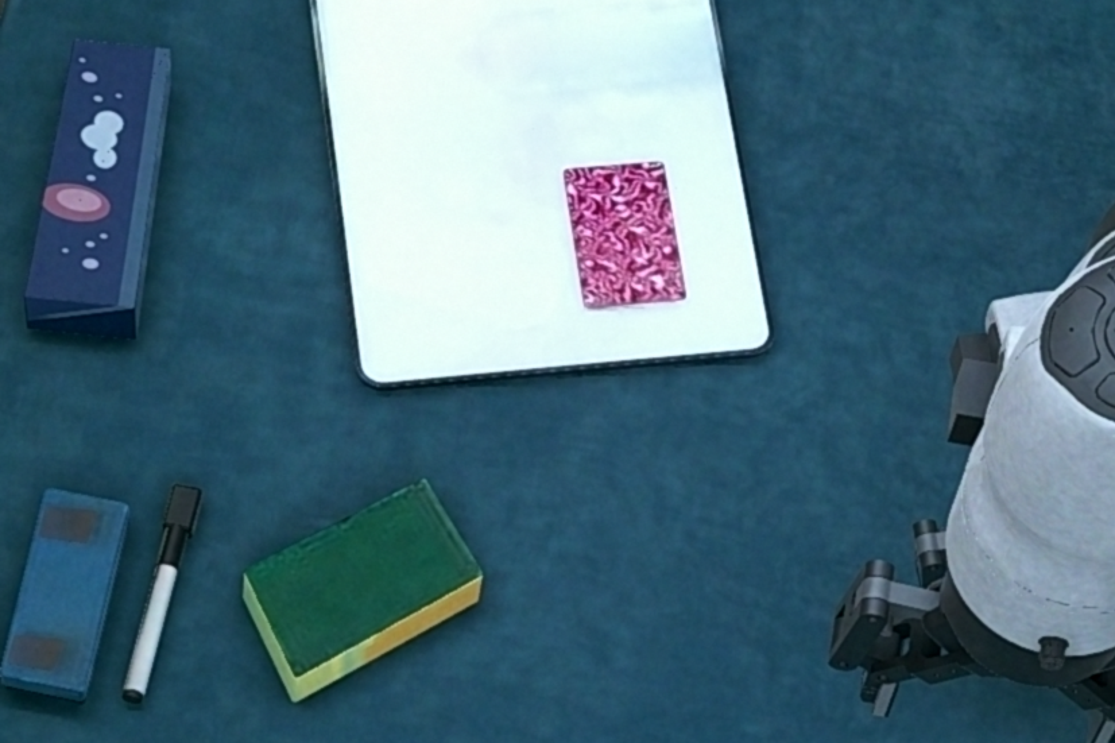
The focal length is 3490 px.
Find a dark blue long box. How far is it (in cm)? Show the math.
Pixel: (86, 181)
Edges: (77, 334), (116, 43)
Span in pixels = √((116 − 77)² + (334 − 43)²) = 294 px
Real span ≈ 16.6 cm
Depth = focal length × real span ÷ span in pixels = 3490 × 16.6 ÷ 294 = 197.1 cm
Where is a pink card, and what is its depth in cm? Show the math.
Pixel: (622, 202)
Edges: (573, 242), (675, 226)
Span in pixels = √((675 − 573)² + (242 − 226)²) = 103 px
Real span ≈ 5.7 cm
Depth = focal length × real span ÷ span in pixels = 3490 × 5.7 ÷ 103 = 193.1 cm
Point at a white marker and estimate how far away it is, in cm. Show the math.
Pixel: (159, 593)
Edges: (130, 703), (167, 565)
Span in pixels = √((167 − 130)² + (703 − 565)²) = 143 px
Real span ≈ 7.5 cm
Depth = focal length × real span ÷ span in pixels = 3490 × 7.5 ÷ 143 = 183.0 cm
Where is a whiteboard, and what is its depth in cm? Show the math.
Pixel: (480, 131)
Edges: (330, 162), (734, 113)
Span in pixels = √((734 − 330)² + (162 − 113)²) = 407 px
Real span ≈ 22.7 cm
Depth = focal length × real span ÷ span in pixels = 3490 × 22.7 ÷ 407 = 194.7 cm
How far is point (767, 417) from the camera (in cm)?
187.1
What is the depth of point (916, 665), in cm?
141.7
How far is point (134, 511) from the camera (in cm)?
180.8
